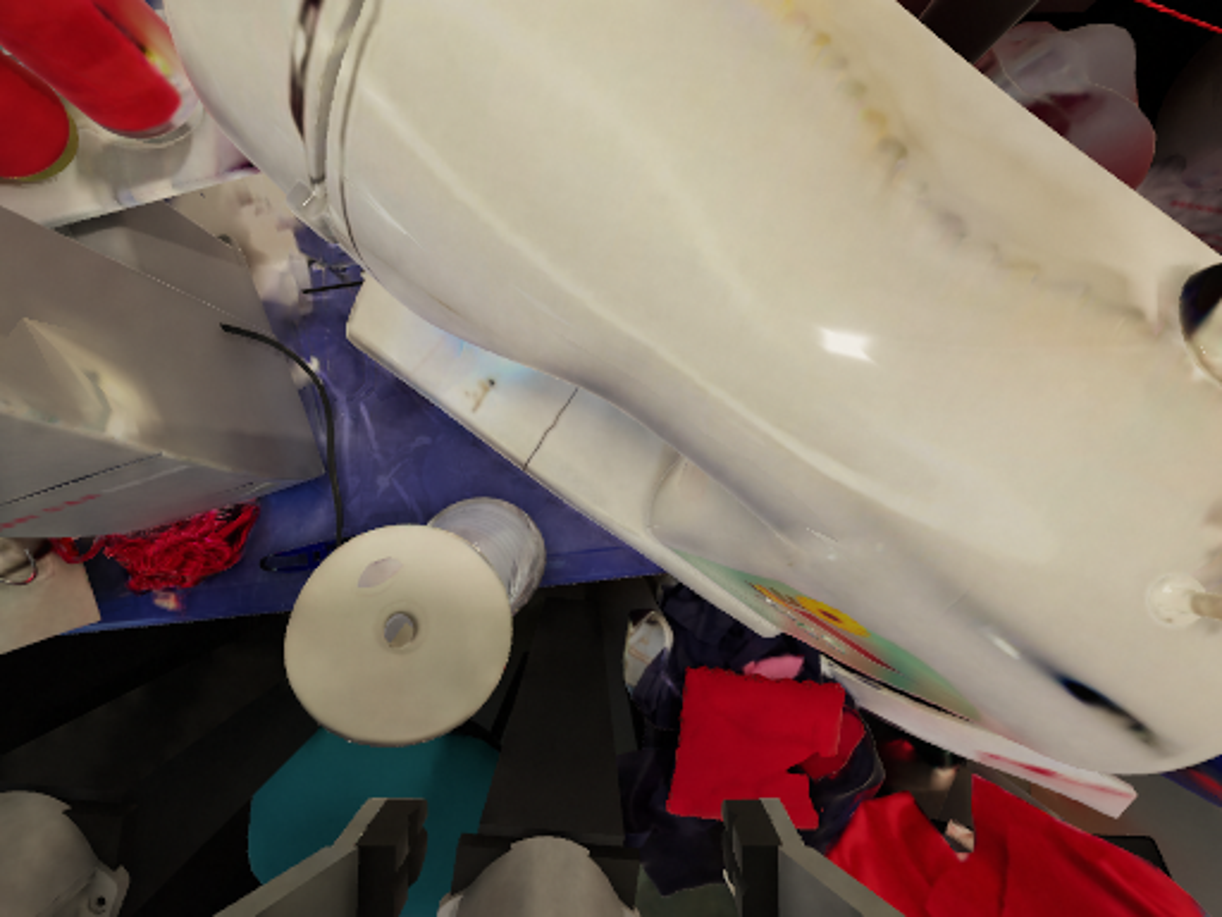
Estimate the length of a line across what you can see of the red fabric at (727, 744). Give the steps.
True span ≈ 18.7 cm
Edge pixels: (678, 738), (808, 756)
Apparent span = √((808 − 678)² + (756 − 738)²) = 131 px
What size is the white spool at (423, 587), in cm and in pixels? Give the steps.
True span ≈ 20.4 cm
Edge pixels: (348, 739), (468, 499)
Apparent span = √((468 − 348)² + (739 − 499)²) = 268 px
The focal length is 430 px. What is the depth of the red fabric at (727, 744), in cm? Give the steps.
Depth = focal length × true span ÷ apparent span = 430 × 18.7 ÷ 131 = 61.4 cm
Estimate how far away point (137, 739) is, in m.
0.453
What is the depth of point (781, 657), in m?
0.661
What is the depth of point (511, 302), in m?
0.122
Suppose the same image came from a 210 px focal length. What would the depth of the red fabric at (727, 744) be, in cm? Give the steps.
Depth = focal length × true span ÷ apparent span = 210 × 18.7 ÷ 131 = 30.0 cm
